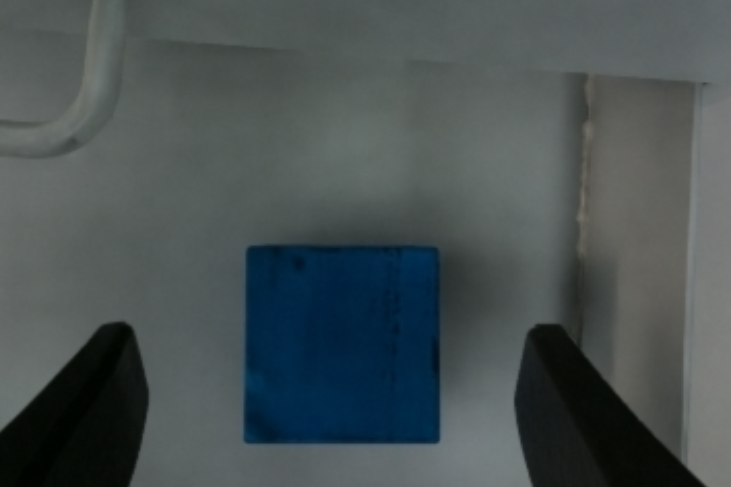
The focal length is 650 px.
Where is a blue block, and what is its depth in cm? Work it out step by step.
Position in the image: (337, 337)
Opposite edges: (341, 244), (341, 443)
Apparent size = 443 - 244 = 199 px
True size ≈ 4.8 cm
Depth = focal length * true size / apparent size = 650 * 4.8 / 199 = 15.7 cm
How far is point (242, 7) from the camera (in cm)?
12.0
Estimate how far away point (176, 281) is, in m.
0.208
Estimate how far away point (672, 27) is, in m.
0.113
